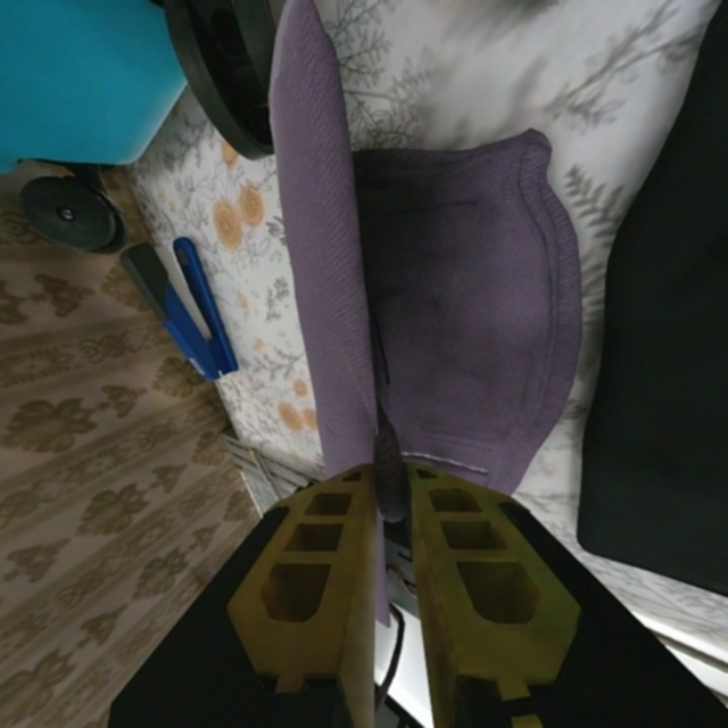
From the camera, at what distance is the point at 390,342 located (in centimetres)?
16.3

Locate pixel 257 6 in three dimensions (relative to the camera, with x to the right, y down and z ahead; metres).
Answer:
(-0.037, -0.123, 0.084)

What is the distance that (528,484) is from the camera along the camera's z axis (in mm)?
159

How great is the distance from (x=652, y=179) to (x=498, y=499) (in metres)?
0.11

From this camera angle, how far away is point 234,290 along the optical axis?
0.819ft

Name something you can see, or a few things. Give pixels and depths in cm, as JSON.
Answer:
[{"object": "purple folded cloth", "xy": [490, 346], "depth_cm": 13.0}]

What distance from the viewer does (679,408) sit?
0.311ft

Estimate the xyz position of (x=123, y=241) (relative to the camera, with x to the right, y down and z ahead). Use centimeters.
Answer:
(-25.7, -13.0, 26.1)

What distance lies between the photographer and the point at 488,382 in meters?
0.14

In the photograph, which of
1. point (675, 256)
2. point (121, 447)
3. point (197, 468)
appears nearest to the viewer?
point (675, 256)

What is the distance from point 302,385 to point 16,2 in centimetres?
23.4

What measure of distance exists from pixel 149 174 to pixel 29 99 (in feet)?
0.45

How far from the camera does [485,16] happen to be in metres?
0.09

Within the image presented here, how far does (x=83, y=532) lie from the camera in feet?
1.03

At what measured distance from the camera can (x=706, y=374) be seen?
86 millimetres

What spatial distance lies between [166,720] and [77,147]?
29.9 centimetres

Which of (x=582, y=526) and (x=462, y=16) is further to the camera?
(x=582, y=526)

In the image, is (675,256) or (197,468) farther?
(197,468)
